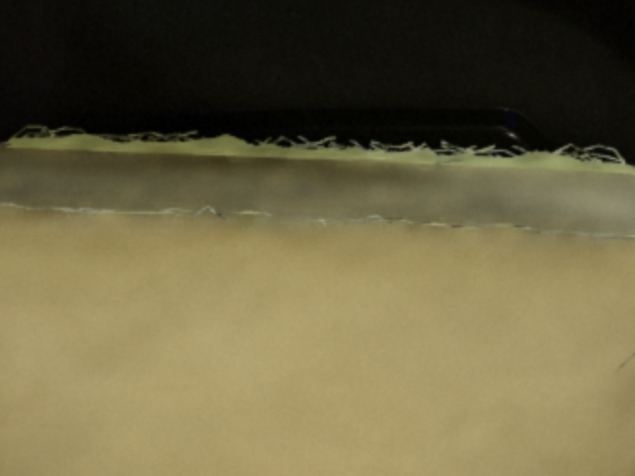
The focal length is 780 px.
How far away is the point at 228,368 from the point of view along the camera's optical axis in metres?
0.07

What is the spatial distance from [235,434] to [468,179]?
33 mm

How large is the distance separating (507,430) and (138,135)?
48 mm

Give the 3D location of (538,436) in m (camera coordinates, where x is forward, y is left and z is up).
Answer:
(0.072, -0.020, -0.018)

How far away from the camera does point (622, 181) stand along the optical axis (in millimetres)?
75

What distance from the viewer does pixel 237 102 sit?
0.277 ft

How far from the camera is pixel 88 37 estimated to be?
3.24 inches

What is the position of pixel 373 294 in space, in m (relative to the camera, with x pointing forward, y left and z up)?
(0.066, -0.005, -0.005)

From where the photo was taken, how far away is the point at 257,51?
82 mm

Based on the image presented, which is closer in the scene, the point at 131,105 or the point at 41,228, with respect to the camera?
the point at 41,228

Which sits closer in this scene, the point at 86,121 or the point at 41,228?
the point at 41,228

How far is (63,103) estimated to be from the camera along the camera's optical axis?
0.09 metres

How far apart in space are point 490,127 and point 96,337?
4.5cm

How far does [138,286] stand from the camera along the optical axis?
0.220 ft

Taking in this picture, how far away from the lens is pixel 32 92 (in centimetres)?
8.5

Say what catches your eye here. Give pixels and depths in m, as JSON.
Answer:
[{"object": "yellow sponge", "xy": [142, 387], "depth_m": 0.072}]

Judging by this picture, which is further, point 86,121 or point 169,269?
point 86,121

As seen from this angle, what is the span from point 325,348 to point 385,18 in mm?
35
